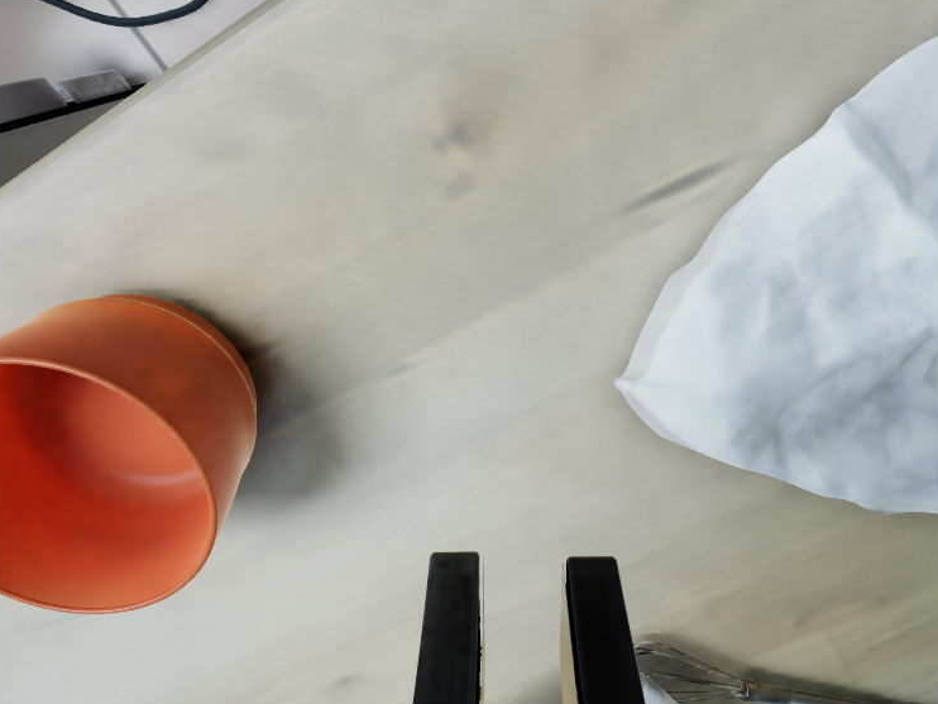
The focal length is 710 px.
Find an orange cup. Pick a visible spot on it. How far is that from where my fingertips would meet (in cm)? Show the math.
Where the fingertips would meet: at (524, 604), depth ≈ 10.6 cm
Orange cup: at (130, 487), depth ≈ 21.4 cm
Forward = object depth - fingertip depth = 21.4 - 10.6 = 10.8 cm
Right of the fingertips ≈ -11.6 cm
Down from the fingertips ≈ 0.5 cm
Total distance = √(forward² + right² + down²) = √(10.8² + (-11.6)² + 0.5²) = 15.9 cm
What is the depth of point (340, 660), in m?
0.260
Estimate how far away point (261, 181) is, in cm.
18.3
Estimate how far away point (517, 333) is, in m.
0.202
